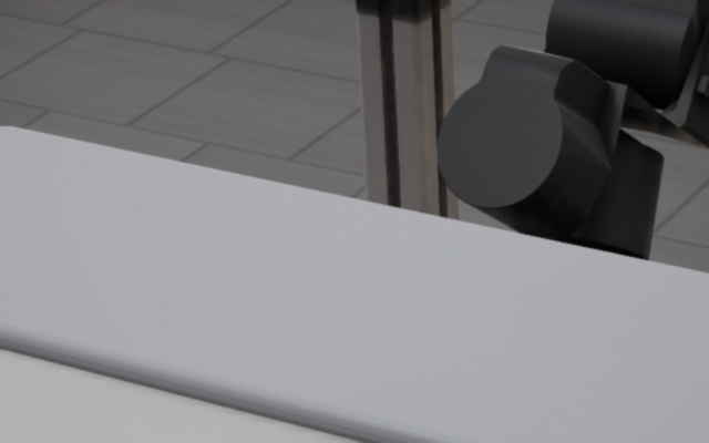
> Please tell me the depth of the surface at (535, 204) as seen from the camera. Use millimeters. Answer in a sentence.
From the lens, the surface at (535, 204) is about 1149 mm away.
> If I'm looking through this camera, how far away is the surface at (461, 441)? Use millimeters. Answer in a sentence.
The camera's distance to the surface at (461, 441) comes out to 887 mm.
> Camera distance of the surface at (656, 158)? Use millimeters. Answer in a sentence.
In this image, the depth of the surface at (656, 158) is roughly 1219 mm.
